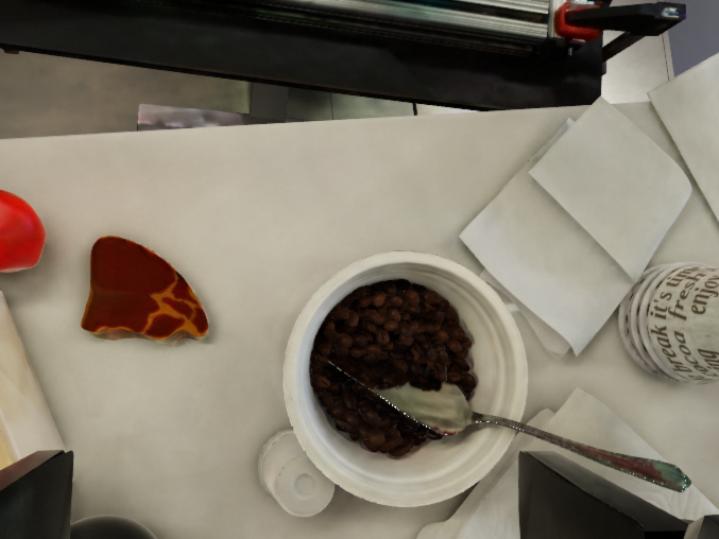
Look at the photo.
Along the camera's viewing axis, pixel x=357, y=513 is 38 cm out.
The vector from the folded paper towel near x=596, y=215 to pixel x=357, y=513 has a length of 27 cm.
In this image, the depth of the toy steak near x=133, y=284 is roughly 33 cm.
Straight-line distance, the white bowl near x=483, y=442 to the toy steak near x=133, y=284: 25 cm.
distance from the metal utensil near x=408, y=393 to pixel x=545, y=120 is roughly 24 cm
